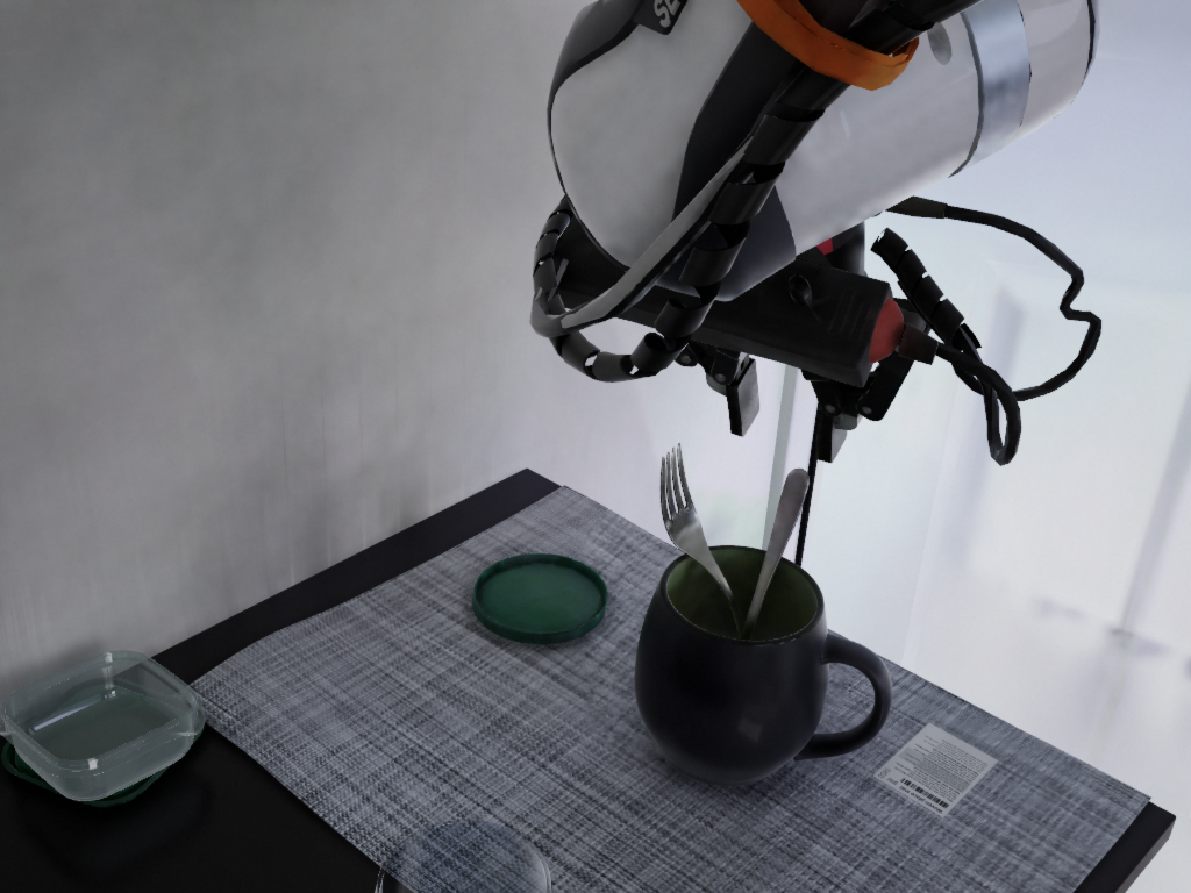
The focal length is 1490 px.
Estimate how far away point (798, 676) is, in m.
0.767
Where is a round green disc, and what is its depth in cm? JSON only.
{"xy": [514, 609], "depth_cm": 94.2}
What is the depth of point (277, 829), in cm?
77.5
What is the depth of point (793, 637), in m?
0.759
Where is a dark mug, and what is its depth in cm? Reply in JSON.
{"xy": [755, 707], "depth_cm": 76.3}
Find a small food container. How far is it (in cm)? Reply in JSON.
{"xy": [87, 706], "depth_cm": 83.4}
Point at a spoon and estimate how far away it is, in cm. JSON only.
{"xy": [791, 505], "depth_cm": 81.7}
